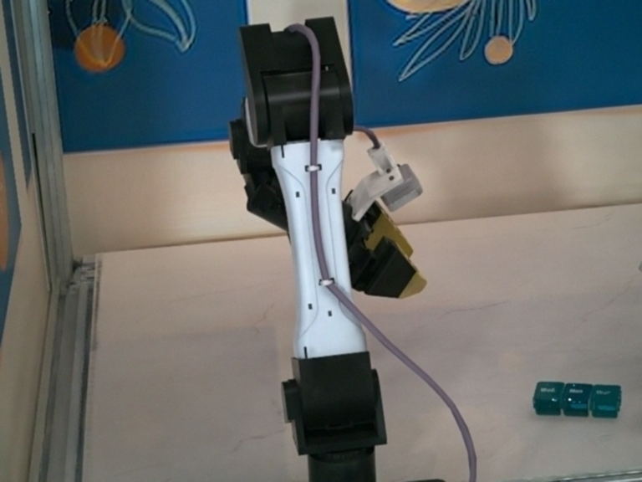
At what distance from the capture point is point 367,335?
224.1 centimetres

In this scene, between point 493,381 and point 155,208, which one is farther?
point 155,208

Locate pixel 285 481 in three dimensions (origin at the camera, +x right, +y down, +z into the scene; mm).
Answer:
(-35, 236, 1929)

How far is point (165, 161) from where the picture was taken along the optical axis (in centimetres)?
252.4

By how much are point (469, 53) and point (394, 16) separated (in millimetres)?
109

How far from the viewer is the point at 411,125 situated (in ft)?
8.311

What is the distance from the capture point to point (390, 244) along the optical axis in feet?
6.753

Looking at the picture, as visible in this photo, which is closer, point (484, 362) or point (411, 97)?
point (484, 362)

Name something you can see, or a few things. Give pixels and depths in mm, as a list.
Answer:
- teal pill organizer (609, 407): 1985 mm

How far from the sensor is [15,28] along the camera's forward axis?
7.891 feet

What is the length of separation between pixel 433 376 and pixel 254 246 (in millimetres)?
471

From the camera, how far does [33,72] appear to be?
2431 millimetres

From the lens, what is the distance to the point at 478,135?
2546 mm

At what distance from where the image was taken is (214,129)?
251.4cm

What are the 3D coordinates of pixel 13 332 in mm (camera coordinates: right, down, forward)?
(-326, 97, 2084)

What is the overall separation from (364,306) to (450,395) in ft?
0.876

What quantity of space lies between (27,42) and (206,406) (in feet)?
1.902

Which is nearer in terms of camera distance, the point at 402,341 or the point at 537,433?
the point at 537,433
